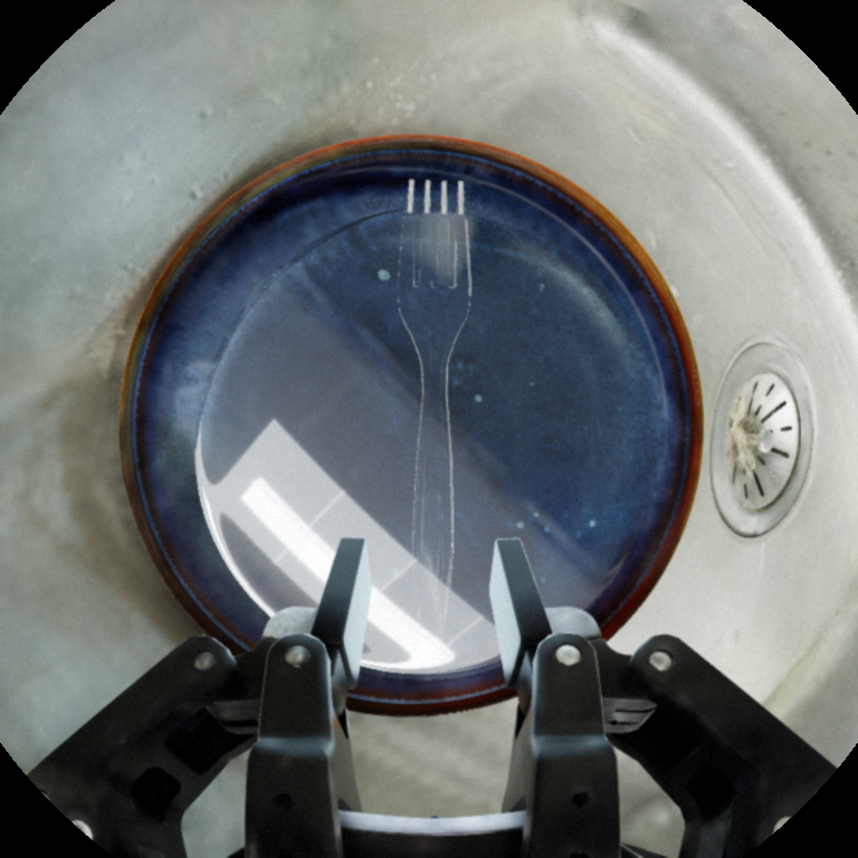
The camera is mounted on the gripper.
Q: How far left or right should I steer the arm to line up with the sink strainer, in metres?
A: right 0.198
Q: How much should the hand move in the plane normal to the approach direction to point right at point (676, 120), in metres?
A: right 0.144 / up 0.202
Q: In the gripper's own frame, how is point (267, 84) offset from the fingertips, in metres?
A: left 0.050 / up 0.149 / forward 0.015
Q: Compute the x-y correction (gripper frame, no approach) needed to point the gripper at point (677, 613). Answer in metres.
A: right 0.137 / down 0.075
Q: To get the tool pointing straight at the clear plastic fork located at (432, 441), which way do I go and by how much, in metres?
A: right 0.001 / up 0.031
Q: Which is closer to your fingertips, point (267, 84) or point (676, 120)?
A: point (267, 84)
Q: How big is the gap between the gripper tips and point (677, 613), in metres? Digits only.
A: 0.158
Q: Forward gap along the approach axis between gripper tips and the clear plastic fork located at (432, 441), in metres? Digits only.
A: 0.020
